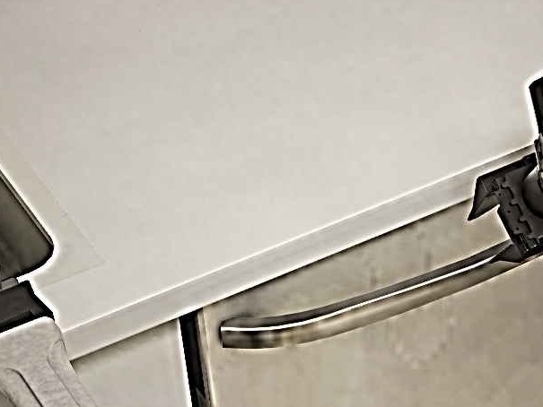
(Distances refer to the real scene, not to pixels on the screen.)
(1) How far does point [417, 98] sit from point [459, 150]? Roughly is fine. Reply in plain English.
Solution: Just about 0.1 m.
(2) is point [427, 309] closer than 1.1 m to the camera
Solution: no
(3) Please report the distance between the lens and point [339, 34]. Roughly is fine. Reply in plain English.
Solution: The depth is 2.5 m.
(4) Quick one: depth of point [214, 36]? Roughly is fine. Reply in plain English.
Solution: Estimated at 2.5 m.
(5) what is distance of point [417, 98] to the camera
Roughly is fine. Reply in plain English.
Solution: It's 2.4 m away.
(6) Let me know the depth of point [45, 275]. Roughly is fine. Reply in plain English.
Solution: I'd say 2.2 m.
